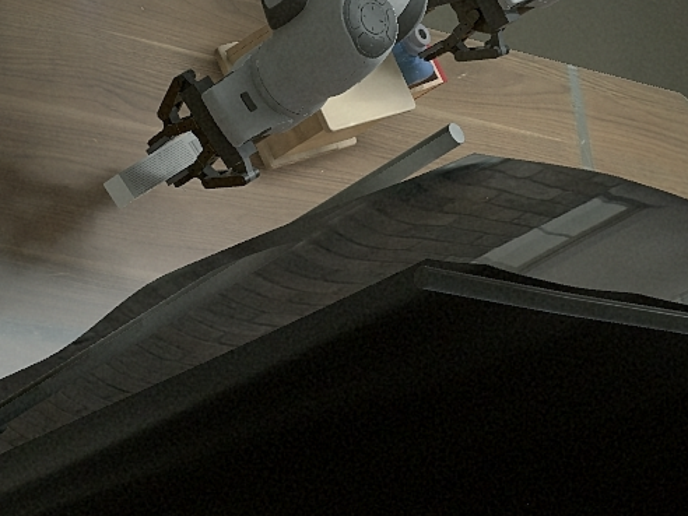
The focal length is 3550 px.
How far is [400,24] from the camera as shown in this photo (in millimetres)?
3578

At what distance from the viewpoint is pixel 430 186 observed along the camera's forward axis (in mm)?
2833

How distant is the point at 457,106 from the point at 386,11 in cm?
71.6

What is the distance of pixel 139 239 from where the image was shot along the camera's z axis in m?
3.763

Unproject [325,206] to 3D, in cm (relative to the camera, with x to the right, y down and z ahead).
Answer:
(-1.5, -4.2, 288.7)

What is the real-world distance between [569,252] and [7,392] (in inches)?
21.47

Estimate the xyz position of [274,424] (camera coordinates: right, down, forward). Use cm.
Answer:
(-6.1, 14.7, 313.9)

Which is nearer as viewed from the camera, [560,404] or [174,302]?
[174,302]

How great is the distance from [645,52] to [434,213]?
3.098 metres

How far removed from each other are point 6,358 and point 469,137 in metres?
0.814

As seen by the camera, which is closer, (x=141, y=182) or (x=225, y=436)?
(x=225, y=436)

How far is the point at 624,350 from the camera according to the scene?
10.134 ft

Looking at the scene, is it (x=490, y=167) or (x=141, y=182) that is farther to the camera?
(x=141, y=182)

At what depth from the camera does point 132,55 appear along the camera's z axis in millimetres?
3861

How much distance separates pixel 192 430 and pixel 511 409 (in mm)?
293

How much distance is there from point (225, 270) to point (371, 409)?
0.866ft

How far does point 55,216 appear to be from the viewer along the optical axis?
145.50 inches

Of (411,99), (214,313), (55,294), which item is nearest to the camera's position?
(214,313)

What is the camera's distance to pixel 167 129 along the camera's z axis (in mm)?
3665

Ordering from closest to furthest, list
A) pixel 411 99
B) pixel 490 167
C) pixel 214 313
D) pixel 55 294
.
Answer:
pixel 490 167 → pixel 214 313 → pixel 55 294 → pixel 411 99

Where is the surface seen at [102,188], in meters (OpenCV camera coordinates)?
(-0.255, -0.074, 3.756)

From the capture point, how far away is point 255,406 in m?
3.078

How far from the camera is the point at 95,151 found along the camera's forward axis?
377.0 cm
